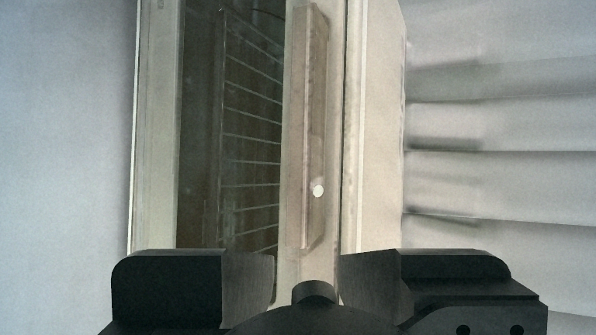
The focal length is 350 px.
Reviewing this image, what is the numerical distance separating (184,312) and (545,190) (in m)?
0.450

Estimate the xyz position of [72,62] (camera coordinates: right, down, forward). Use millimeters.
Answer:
(-165, -77, 257)

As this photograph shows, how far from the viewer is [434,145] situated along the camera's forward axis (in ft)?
1.522

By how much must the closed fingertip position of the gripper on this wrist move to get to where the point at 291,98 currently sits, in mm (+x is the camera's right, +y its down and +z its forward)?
(-7, -83, 21)

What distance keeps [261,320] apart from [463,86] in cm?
48.7

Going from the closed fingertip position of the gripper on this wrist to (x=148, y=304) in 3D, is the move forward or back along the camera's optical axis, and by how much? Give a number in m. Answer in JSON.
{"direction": "back", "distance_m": 0.077}

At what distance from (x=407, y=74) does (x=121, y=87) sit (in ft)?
1.231

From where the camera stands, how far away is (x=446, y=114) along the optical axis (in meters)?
0.457

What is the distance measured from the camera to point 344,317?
64 millimetres

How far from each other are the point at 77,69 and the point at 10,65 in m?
0.044

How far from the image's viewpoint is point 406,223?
18.61 inches

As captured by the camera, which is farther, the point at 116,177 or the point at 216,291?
the point at 116,177

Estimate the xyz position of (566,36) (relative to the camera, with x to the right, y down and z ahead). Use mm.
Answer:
(313, -153, 410)

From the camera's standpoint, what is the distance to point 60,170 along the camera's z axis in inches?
9.87

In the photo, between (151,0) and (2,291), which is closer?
(2,291)

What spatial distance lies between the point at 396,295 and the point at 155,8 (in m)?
0.266

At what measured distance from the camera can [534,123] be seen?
418 mm

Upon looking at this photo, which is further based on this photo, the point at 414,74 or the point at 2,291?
the point at 414,74

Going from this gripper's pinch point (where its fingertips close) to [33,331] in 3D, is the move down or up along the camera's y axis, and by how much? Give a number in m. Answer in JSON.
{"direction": "down", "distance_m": 0.065}

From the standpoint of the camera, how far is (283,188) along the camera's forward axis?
21.8 cm

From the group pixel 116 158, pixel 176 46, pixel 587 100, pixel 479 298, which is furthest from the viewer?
pixel 587 100

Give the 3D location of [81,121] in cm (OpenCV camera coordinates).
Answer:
(-16.3, -3.5, 26.4)

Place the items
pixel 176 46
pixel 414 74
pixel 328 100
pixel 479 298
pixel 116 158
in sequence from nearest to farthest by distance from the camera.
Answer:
pixel 479 298
pixel 328 100
pixel 176 46
pixel 116 158
pixel 414 74

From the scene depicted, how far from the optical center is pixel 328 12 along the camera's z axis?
20.8 cm

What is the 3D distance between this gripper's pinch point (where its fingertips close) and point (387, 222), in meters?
0.152

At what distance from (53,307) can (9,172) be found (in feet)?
0.326

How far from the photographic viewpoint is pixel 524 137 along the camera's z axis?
16.55 inches
